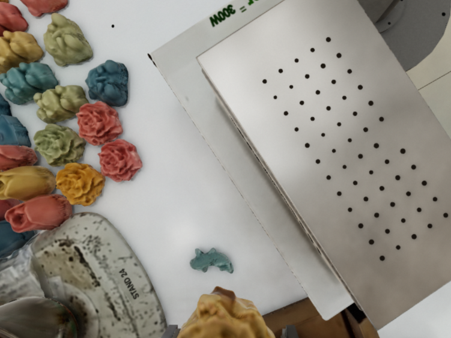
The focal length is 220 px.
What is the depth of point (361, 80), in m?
0.114
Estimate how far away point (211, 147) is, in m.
0.177
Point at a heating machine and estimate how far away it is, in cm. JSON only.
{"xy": [258, 86], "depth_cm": 11.4}
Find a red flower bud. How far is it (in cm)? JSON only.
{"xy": [23, 216], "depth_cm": 22.0}
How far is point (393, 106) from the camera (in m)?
0.114
